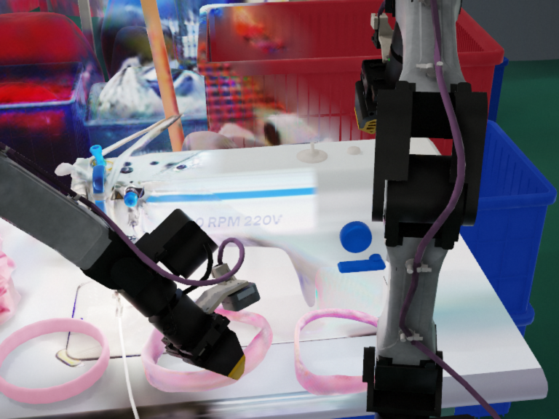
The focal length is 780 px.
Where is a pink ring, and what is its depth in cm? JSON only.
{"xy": [319, 384], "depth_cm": 100.4}
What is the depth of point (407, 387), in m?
0.858
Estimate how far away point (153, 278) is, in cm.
94.4
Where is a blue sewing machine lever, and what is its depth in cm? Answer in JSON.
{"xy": [374, 265], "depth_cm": 109.7}
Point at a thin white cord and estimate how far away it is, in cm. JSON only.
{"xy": [127, 374], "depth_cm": 104.8}
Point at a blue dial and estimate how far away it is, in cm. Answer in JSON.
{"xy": [359, 235], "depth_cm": 105.8}
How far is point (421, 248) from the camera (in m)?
0.700
